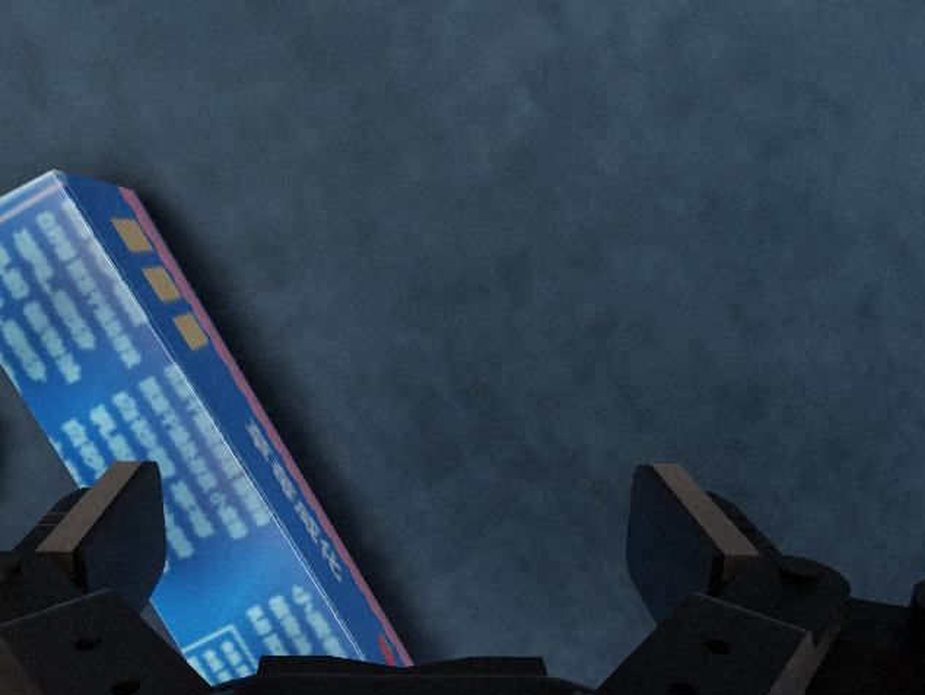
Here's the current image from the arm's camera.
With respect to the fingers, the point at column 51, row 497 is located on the left.
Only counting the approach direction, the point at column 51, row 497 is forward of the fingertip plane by 10 centimetres.
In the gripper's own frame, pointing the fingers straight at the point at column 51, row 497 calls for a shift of 11 centimetres left and 5 centimetres down.
